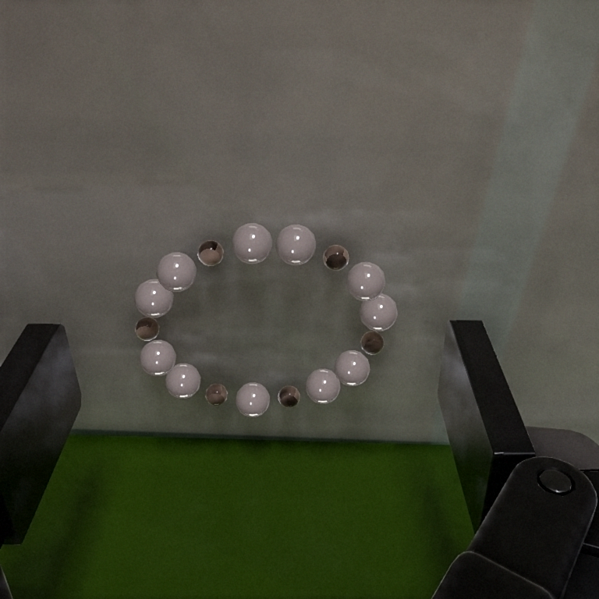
The pale pink bead bracelet at (170, 279) and the spot at (384, 554) sit about 3.2 in from each other.
Measured from the camera, the spot at (352, 455) is 7.1 in away.
In camera coordinates, the pale pink bead bracelet at (170, 279) has a depth of 5.5 in.
The camera sees the spot at (150, 571) at a depth of 5.9 in.
The distance between the lens and the spot at (210, 539) is 6.2 in.
